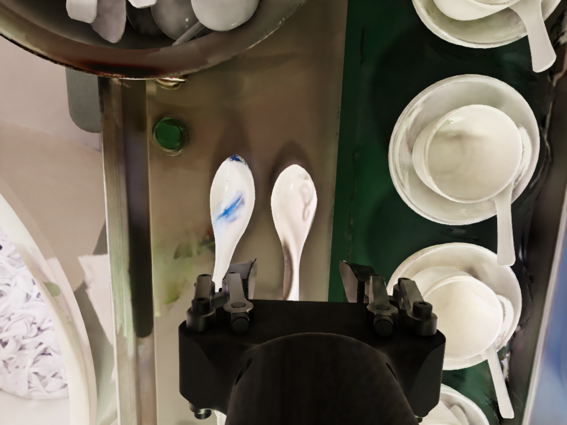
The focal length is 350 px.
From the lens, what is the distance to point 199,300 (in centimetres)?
12.1

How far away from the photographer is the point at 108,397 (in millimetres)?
718

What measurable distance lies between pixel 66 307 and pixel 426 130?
1.754ft

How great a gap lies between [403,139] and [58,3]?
270 mm

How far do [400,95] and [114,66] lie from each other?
232mm

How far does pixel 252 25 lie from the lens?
0.17 meters

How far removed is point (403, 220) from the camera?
0.33 meters

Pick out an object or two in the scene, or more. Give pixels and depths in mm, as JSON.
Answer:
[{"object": "spoon", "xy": [508, 257], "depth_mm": 250}, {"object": "green disc", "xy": [177, 139], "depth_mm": 270}, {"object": "cup", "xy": [471, 164], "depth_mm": 296}]

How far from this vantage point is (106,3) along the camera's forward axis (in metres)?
0.21

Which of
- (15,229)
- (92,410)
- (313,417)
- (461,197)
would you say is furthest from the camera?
(92,410)

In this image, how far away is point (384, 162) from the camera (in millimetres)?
318

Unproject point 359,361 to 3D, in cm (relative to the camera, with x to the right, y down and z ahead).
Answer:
(1.8, 3.6, 8.3)

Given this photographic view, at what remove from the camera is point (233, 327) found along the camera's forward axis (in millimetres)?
116

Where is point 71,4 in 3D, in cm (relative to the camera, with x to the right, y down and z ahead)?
(-11.9, -11.7, 19.4)

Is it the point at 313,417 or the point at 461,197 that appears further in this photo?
the point at 461,197

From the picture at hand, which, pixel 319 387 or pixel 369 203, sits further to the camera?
pixel 369 203

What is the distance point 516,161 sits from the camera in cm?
25.2
